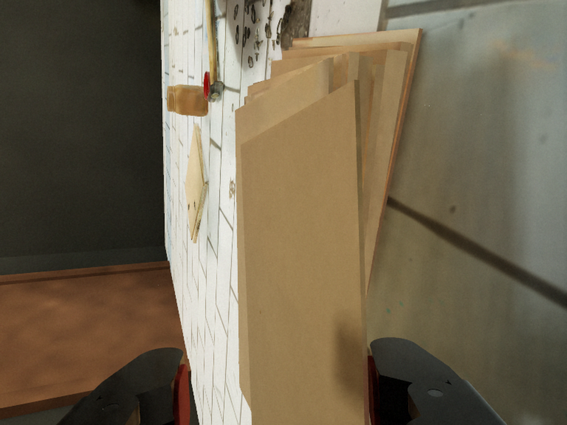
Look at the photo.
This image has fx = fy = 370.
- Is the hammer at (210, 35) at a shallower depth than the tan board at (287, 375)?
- No.
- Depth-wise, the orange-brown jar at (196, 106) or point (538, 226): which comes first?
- Point (538, 226).
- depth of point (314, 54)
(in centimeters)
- About 35.3 centimeters.
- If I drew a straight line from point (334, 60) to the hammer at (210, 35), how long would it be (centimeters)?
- About 65.1 centimeters.
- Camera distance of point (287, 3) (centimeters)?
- About 44.5 centimeters.
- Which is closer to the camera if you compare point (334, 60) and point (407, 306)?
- Point (334, 60).
